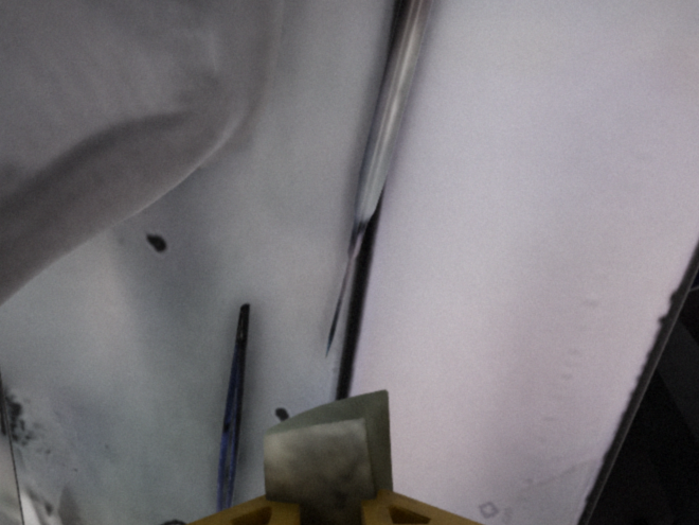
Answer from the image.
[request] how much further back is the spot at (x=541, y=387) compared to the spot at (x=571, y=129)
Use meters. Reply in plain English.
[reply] 0.035 meters, approximately.
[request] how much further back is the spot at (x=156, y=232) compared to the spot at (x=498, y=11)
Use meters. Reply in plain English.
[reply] 0.054 meters, approximately.
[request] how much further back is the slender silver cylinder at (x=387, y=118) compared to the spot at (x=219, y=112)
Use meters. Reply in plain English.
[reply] 0.026 meters, approximately.
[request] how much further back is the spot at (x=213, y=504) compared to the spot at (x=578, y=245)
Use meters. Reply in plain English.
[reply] 0.084 meters, approximately.
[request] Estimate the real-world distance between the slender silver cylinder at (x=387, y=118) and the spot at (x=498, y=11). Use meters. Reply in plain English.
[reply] Close to 0.046 meters.
